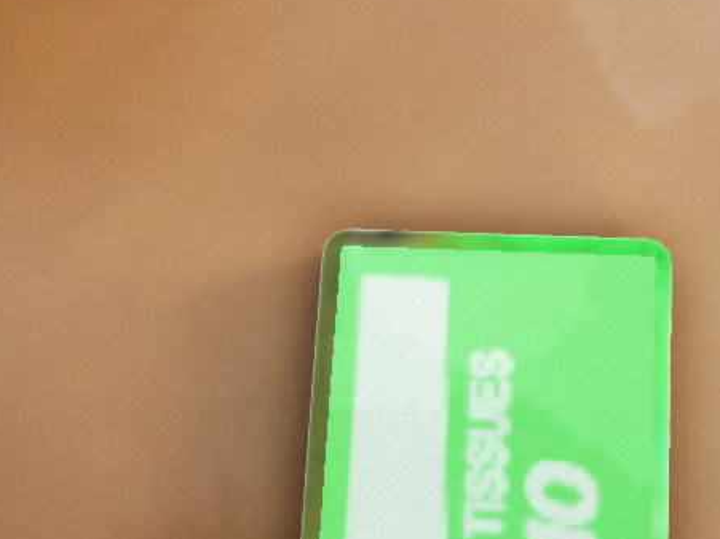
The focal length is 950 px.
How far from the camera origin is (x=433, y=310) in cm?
12.7

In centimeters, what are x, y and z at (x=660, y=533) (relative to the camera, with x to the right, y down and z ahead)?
(3.9, 3.4, 12.1)

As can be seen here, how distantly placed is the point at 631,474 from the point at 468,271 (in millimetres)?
34

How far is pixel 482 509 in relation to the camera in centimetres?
12.3

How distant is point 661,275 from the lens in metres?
0.127

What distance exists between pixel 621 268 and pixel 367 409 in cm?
3.9

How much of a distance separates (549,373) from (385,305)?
0.078 ft

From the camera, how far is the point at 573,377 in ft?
0.410

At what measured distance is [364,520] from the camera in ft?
0.406

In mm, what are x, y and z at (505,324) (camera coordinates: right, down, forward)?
(19, 7, 127)

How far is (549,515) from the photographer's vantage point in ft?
0.401

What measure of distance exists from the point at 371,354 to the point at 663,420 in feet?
0.129

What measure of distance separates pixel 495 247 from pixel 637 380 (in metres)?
0.026

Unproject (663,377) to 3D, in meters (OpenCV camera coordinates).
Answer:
(0.040, 0.014, 0.125)

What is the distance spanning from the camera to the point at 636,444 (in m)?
0.123

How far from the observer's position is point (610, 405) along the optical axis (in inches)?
4.88

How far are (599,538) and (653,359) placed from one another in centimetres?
2.4

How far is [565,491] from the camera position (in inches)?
4.83
